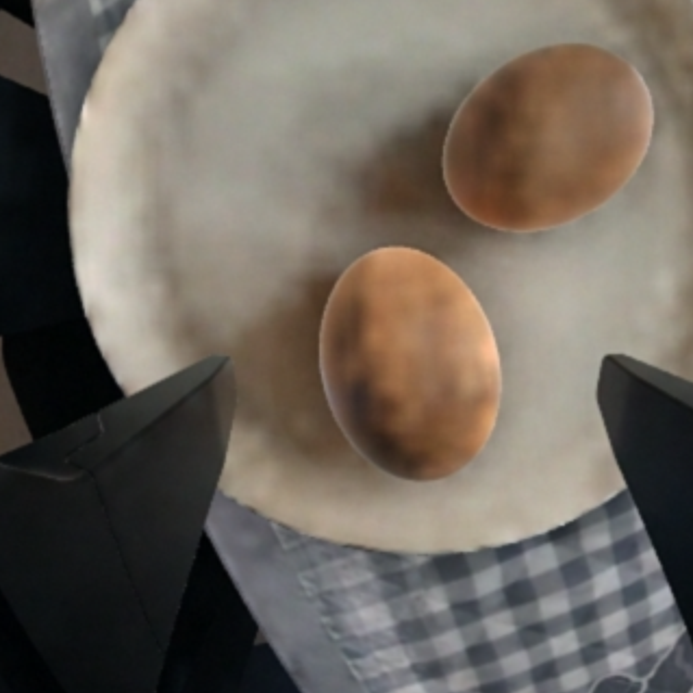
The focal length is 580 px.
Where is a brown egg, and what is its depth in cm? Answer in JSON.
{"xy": [587, 109], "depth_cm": 12.0}
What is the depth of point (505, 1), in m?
0.160
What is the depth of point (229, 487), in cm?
14.4
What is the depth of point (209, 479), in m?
0.091
